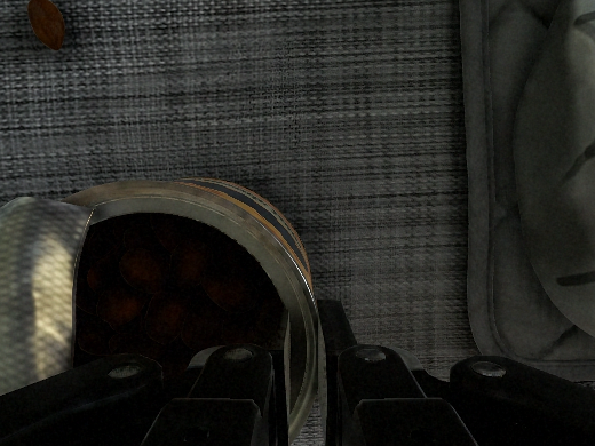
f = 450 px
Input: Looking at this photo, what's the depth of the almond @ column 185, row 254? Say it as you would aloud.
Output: one hundred thirty-two millimetres
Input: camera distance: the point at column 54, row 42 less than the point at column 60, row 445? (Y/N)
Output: N
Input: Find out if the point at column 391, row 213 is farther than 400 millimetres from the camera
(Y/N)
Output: N
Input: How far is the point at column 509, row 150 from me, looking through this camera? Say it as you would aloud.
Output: one hundred seventy millimetres
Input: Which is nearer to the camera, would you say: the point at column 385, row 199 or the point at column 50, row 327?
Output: the point at column 50, row 327
